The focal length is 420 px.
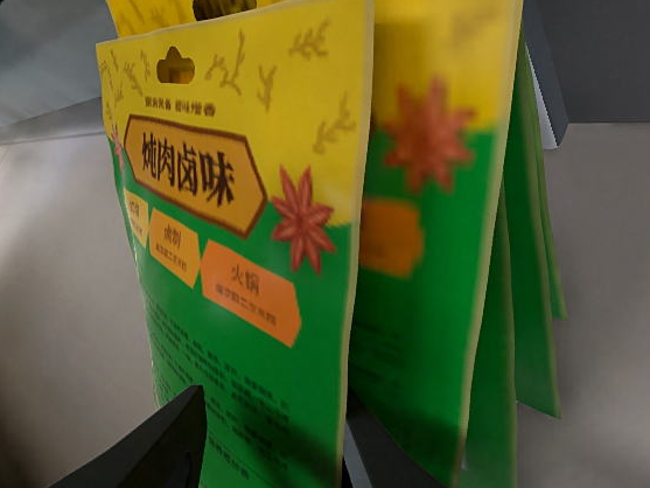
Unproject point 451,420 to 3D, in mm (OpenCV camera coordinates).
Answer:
(26, 37, 89)

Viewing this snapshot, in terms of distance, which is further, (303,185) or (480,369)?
(480,369)

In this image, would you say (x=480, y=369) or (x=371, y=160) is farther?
(x=480, y=369)

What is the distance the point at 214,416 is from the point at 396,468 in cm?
7.0

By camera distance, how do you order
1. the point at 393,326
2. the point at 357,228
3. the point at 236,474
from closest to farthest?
1. the point at 357,228
2. the point at 393,326
3. the point at 236,474

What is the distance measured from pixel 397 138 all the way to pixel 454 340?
38 mm

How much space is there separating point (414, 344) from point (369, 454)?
0.086 ft

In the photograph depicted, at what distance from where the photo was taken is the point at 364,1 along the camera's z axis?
2.22 inches

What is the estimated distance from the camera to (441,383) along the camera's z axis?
0.284 ft

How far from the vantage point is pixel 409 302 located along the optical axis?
0.269ft

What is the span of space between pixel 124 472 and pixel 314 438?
0.042 m

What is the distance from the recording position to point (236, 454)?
112mm

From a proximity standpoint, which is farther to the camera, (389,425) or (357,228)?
(389,425)

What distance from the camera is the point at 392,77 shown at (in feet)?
0.223

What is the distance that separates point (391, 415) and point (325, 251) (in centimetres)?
4.9

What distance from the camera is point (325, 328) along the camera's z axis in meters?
0.077

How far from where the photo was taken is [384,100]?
7.1cm

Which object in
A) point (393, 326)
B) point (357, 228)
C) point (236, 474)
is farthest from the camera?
point (236, 474)

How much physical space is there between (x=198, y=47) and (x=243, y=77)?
20 millimetres

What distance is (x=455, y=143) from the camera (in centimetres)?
6.5

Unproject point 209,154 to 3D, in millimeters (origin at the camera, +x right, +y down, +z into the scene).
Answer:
(-27, -21, 98)

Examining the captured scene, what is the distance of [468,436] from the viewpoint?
11.3 centimetres

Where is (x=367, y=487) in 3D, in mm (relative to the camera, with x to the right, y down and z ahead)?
(6, 35, 60)
